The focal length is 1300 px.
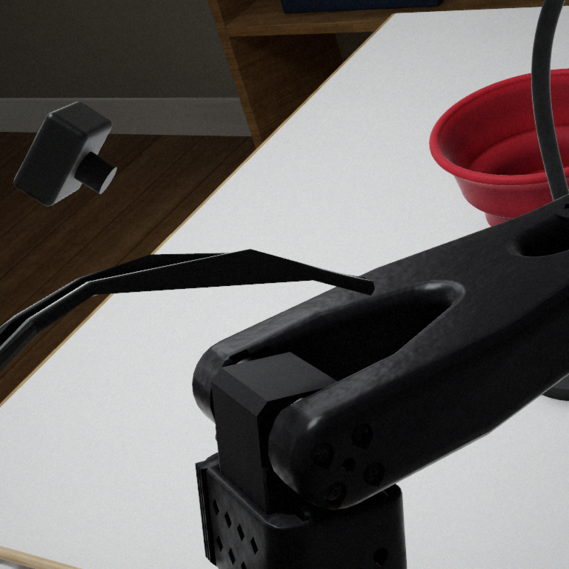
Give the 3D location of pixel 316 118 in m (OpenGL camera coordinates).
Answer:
(0.026, 0.136, -1.060)

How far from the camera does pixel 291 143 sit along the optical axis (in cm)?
103.3

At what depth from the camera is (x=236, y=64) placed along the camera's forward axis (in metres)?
2.30

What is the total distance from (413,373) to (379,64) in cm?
85.6

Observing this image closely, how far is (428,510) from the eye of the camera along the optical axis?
64.3 centimetres

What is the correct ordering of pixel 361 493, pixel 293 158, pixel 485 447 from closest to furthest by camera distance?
pixel 361 493
pixel 485 447
pixel 293 158

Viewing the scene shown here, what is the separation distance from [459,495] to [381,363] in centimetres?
36.7

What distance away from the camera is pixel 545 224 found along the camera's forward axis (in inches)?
13.63

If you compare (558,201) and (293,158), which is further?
(293,158)

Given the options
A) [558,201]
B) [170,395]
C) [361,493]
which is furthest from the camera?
[170,395]

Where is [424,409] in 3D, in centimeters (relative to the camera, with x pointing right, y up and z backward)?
(3.1, -2.8, -28.7)

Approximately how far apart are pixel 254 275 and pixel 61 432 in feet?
1.70

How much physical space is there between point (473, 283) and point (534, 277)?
0.051ft

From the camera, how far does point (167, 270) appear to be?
0.28 metres

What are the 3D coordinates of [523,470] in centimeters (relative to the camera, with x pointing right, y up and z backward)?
(11.9, -9.3, -64.8)

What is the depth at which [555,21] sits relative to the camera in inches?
23.47

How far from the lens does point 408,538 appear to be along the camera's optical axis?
2.069 feet

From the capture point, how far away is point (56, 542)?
2.301 ft

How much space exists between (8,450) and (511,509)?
1.051 ft

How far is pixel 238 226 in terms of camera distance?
0.94 meters

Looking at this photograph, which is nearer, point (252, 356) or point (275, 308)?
point (252, 356)

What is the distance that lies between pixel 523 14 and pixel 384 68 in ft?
0.43

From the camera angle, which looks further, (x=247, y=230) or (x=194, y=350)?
(x=247, y=230)
